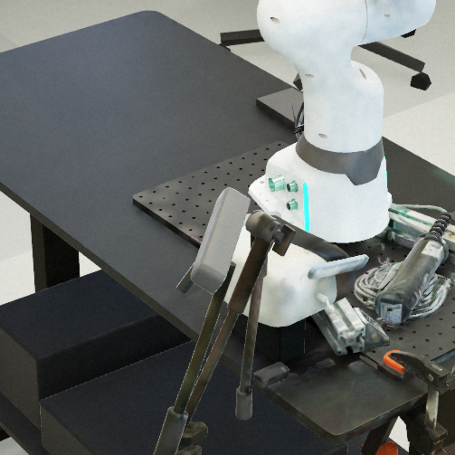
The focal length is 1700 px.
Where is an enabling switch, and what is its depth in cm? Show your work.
Location: (393, 287)
Edges: (407, 256), (444, 301)
Apparent span = √((444 - 407)² + (301 - 256)²) = 58 px
Real span ≈ 8.2 cm
Depth = focal length × real span / apparent span = 1700 × 8.2 / 58 = 240.3 cm
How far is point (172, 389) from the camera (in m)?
2.976
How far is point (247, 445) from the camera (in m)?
2.848
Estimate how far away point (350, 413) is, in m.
2.181
